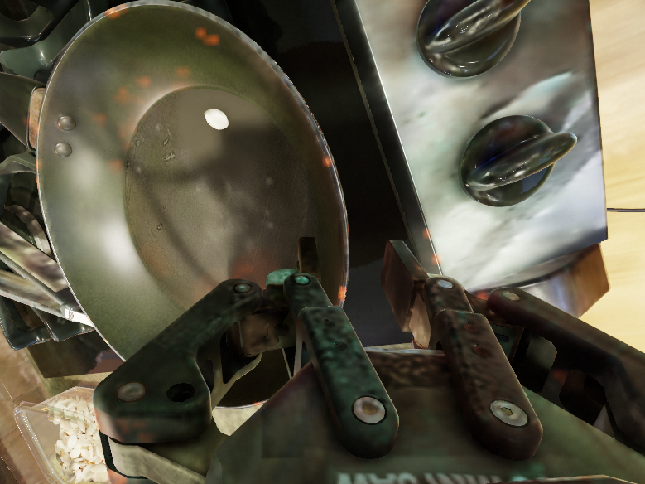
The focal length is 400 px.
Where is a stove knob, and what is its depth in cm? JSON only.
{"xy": [499, 176], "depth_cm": 19.7}
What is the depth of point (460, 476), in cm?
6.9
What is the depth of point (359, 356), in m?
0.087
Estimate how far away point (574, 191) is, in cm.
22.4
